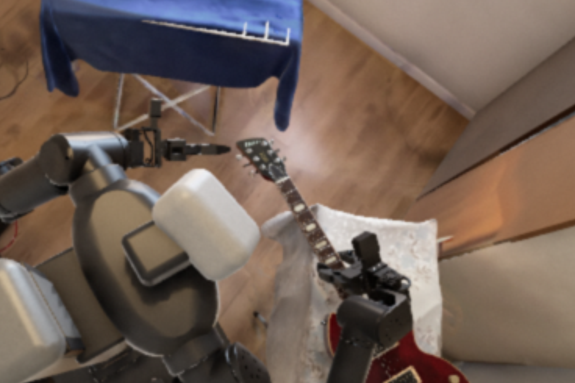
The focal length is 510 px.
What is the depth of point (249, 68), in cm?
166.7
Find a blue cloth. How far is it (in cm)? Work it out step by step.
Pixel: (88, 8)
Edge pixels: (40, 33), (301, 44)
Span in pixels = √((301 − 40)² + (44 − 33)²) = 261 px
Physical span ≈ 79.8 cm
Depth = focal length × physical span ÷ span in pixels = 510 × 79.8 ÷ 261 = 155.9 cm
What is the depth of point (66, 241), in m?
2.135
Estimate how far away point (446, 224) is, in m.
1.700
